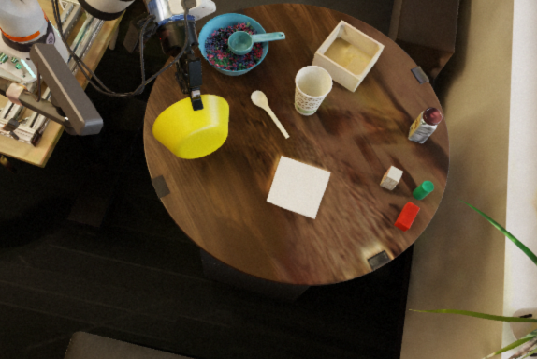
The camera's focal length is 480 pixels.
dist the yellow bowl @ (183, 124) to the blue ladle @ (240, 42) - 0.359 m
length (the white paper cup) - 0.123 m
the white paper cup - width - 0.086 m
